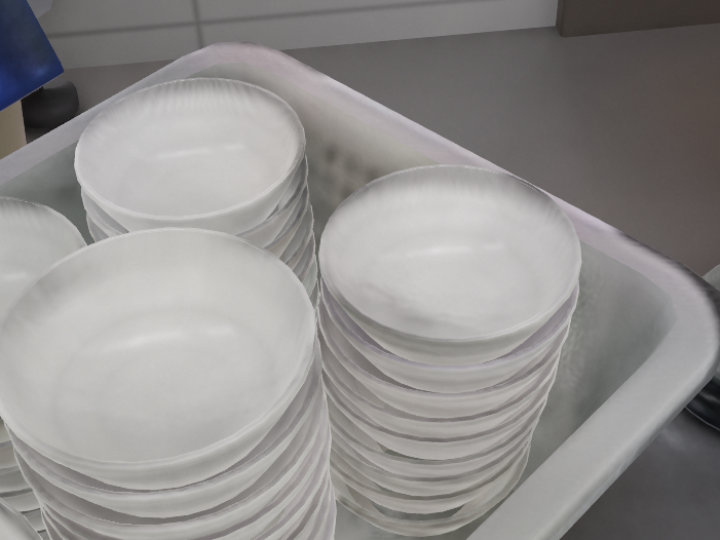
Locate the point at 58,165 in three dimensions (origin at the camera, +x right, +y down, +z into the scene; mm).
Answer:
(-107, -37, 419)

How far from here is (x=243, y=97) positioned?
40.4 centimetres

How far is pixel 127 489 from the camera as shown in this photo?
0.27 m

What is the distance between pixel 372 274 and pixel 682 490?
0.15 meters

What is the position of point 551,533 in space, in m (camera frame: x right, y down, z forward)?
(0.049, 0.067, 0.301)

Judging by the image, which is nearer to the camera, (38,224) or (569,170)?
(38,224)

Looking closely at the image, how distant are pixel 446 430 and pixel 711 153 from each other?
11.42 inches

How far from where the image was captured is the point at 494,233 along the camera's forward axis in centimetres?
36.2

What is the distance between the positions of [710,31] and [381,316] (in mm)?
374

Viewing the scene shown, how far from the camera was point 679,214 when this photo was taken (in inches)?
21.05

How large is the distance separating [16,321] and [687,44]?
456mm

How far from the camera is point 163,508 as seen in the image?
25.5 cm

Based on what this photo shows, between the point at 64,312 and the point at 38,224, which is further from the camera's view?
the point at 38,224

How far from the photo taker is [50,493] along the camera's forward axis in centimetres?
26.4

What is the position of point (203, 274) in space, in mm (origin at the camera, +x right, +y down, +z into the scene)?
(-39, 1, 296)

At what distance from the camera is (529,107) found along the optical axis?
1.955 feet

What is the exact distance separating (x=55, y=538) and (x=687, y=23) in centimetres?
47.8

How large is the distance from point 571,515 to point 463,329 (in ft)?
0.21

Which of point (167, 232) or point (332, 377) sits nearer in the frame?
point (167, 232)

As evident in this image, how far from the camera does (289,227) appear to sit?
0.38 meters

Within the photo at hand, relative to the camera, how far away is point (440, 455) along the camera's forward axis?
34.9 centimetres

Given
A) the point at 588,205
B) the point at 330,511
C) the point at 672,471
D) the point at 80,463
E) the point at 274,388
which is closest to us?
the point at 80,463

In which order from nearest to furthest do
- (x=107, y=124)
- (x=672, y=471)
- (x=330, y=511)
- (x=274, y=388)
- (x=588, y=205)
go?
(x=274, y=388), (x=330, y=511), (x=107, y=124), (x=672, y=471), (x=588, y=205)
